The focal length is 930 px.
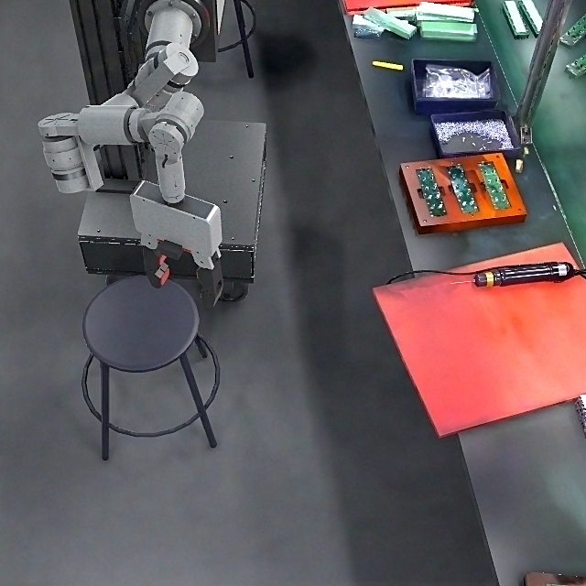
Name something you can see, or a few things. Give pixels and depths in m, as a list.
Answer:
- dark blue deep tray (434, 103): 2.497 m
- stool (159, 320): 2.476 m
- shallow screw tray (466, 148): 2.460 m
- orange fixture plate (413, 192): 2.321 m
- green circuit board (498, 203): 2.310 m
- grey metal upright post (542, 58): 2.284 m

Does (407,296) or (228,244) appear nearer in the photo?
(407,296)

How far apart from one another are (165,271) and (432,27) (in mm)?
1216

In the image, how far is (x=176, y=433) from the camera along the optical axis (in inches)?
109.90

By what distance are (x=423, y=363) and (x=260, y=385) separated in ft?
3.099

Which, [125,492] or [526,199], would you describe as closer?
[526,199]

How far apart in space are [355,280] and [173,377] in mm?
708

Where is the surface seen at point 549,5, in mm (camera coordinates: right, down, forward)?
(606, -680, 2186)

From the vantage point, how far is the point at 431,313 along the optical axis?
212.9 cm

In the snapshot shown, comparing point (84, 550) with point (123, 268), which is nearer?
point (84, 550)

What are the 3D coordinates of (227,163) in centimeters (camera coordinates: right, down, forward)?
(-20.4, -40.5, 289.1)

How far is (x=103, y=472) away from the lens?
2710 mm

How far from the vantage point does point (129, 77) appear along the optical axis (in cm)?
253.7

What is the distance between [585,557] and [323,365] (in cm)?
126.6

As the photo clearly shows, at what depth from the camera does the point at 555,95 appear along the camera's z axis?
2601 mm

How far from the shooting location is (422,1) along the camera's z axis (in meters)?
2.802

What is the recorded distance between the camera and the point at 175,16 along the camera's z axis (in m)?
2.089

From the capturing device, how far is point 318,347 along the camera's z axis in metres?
2.986
